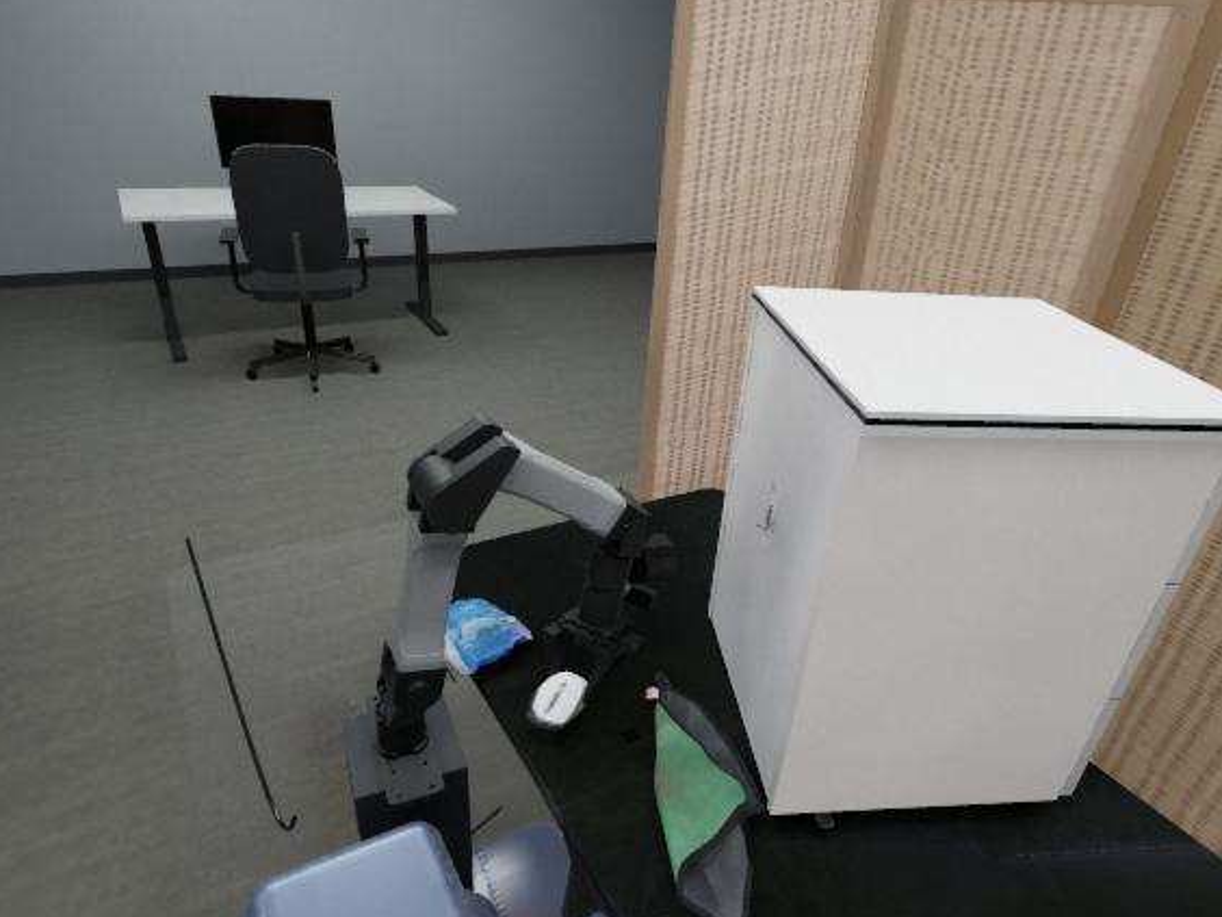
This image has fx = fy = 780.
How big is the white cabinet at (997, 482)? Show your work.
True size: about 63.2 cm
Edges: (952, 806), (1023, 299)
Size in pixels = sqrt((1023 - 952)^2 + (806 - 299)^2) = 512 px
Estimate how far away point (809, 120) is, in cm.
149.4
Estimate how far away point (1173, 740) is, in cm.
144.0
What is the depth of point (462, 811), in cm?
105.1
